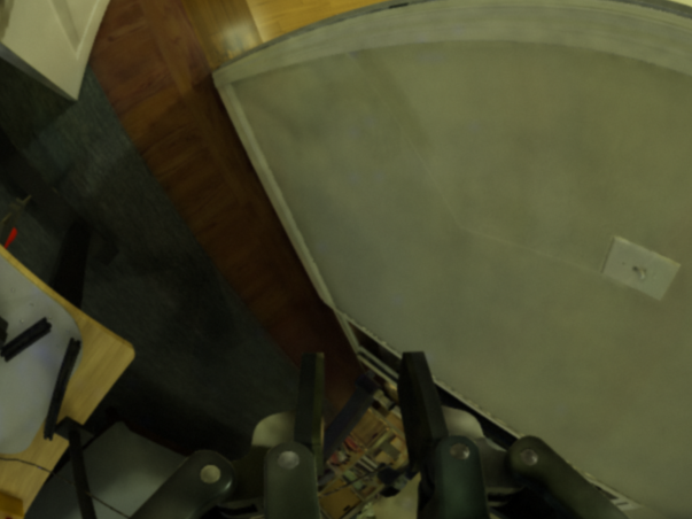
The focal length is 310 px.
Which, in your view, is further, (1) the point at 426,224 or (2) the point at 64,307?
(1) the point at 426,224

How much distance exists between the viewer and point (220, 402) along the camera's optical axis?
1.608 meters

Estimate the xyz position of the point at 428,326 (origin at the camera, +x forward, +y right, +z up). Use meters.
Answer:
(1.021, 0.287, -0.232)

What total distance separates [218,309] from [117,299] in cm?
50.0

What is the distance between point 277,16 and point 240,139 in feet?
1.924

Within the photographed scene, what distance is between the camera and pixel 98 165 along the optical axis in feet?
2.648

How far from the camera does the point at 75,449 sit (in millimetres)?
343

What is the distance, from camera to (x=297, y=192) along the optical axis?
1.111 meters

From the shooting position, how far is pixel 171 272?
116.3 centimetres

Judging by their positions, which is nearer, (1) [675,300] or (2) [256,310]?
(1) [675,300]

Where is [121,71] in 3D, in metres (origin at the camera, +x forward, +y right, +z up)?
(0.729, -0.787, 0.660)

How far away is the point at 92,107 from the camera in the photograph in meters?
0.709

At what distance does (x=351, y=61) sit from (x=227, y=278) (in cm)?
114.0

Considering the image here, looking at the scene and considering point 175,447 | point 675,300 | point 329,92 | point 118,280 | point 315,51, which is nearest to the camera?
point 675,300

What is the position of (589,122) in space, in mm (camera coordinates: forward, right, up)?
(279, 314, 172)

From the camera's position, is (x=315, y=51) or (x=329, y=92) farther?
(x=329, y=92)

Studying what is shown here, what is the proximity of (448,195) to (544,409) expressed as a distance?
76.3 cm

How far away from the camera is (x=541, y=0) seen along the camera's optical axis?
21.3 centimetres

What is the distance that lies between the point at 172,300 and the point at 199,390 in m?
0.616

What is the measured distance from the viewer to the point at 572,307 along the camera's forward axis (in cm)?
48.3

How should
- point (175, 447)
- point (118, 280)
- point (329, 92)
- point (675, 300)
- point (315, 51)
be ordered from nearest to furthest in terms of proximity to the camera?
point (675, 300) → point (315, 51) → point (329, 92) → point (118, 280) → point (175, 447)

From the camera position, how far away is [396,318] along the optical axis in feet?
3.914

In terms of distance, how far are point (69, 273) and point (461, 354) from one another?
116.7 cm
